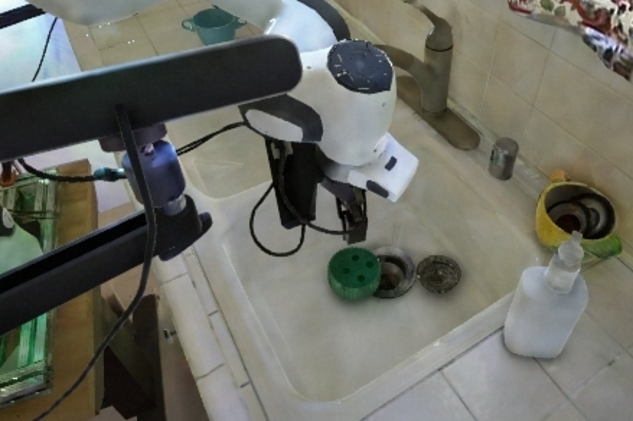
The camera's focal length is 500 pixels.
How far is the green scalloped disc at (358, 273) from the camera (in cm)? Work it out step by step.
Actual size ≈ 9.9 cm
Endpoints: (327, 273), (380, 273)
Apparent size = 380 - 327 = 53 px
Distance from the camera = focal length × actual size / apparent size = 500 × 9.9 / 53 = 93.4 cm
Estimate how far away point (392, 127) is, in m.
1.00
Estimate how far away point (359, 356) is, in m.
0.85
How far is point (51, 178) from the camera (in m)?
0.65
